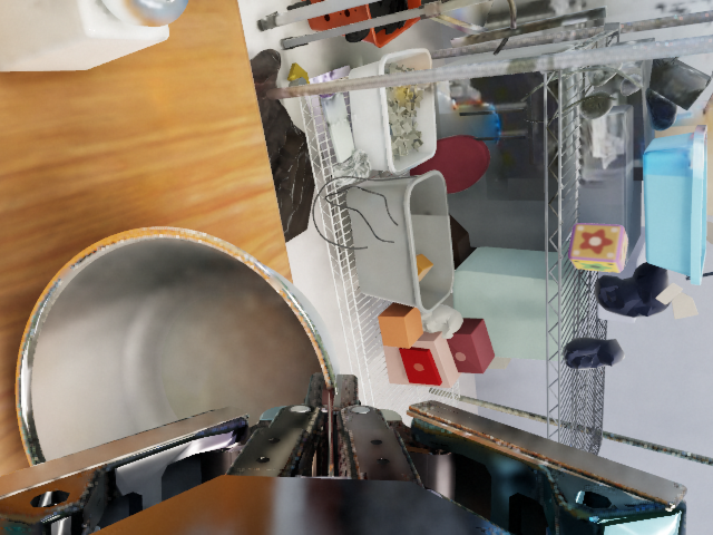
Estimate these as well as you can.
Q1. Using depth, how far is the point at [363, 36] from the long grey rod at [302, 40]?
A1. approx. 0.152 metres

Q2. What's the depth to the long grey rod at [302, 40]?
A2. approx. 1.289 metres

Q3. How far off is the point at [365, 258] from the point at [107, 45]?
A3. approx. 1.272 metres

